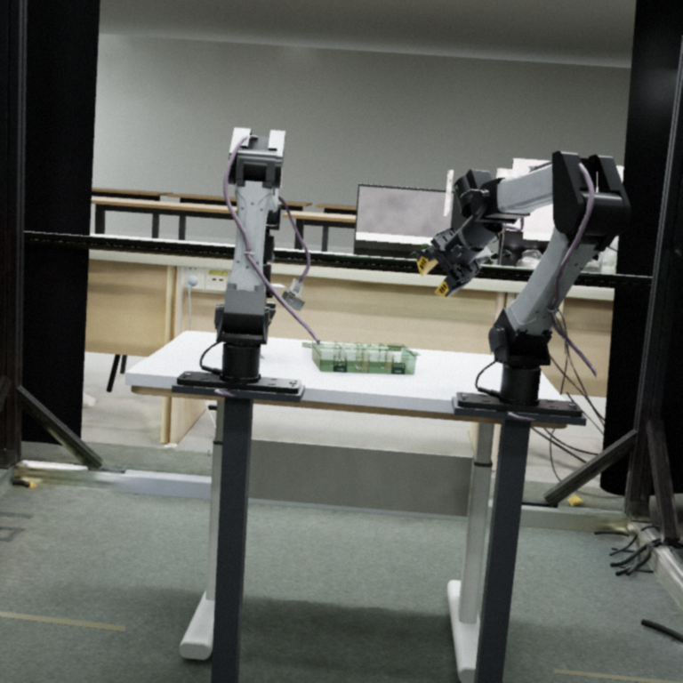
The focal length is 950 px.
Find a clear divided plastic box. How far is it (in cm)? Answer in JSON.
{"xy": [331, 357], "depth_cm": 180.4}
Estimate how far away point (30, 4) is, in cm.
283.1
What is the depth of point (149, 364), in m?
1.774
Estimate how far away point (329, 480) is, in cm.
215.9
